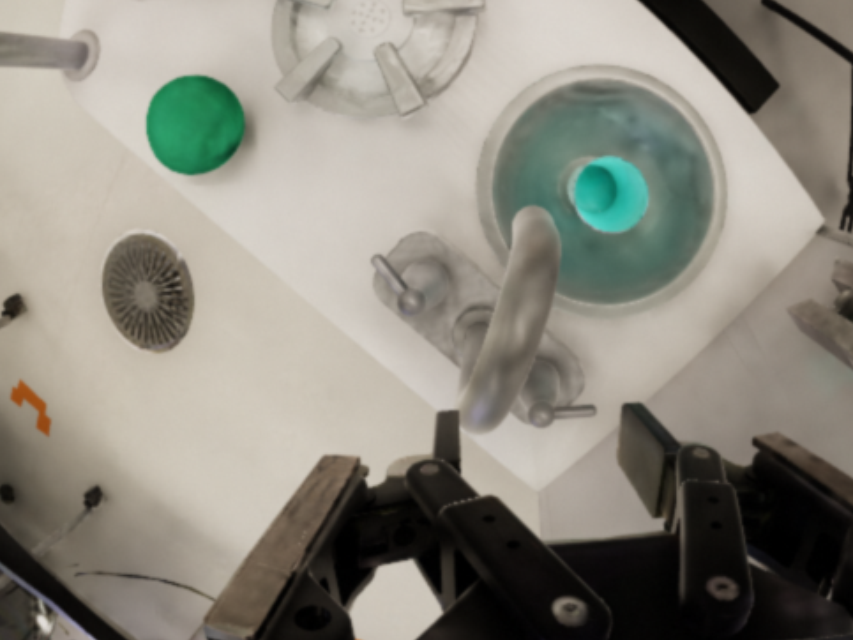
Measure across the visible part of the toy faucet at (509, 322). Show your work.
Physical size ≈ 9.2 cm
Opposite edges: (466, 431), (552, 217)
Size in the image = √((552 − 466)² + (431 − 217)²) = 231 px
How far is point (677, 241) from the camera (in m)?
0.326
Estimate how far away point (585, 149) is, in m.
0.343
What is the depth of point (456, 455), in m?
0.133
